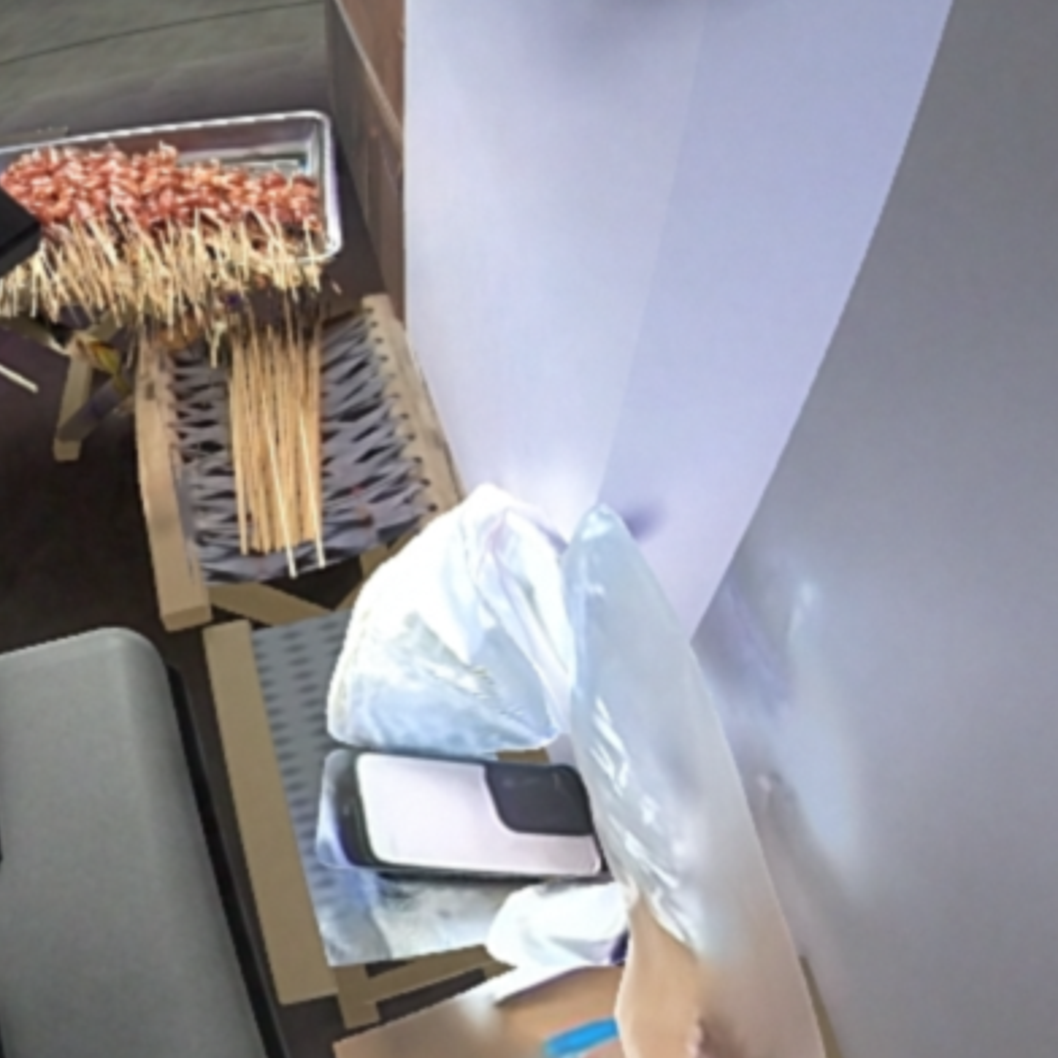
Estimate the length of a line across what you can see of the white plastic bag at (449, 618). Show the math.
Real size ≈ 15.2 cm
Edges: (449, 511), (449, 754)
Apparent size = 754 − 511 = 243 px
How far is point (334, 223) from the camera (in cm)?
81.2
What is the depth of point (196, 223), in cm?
74.6
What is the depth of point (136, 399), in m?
0.73
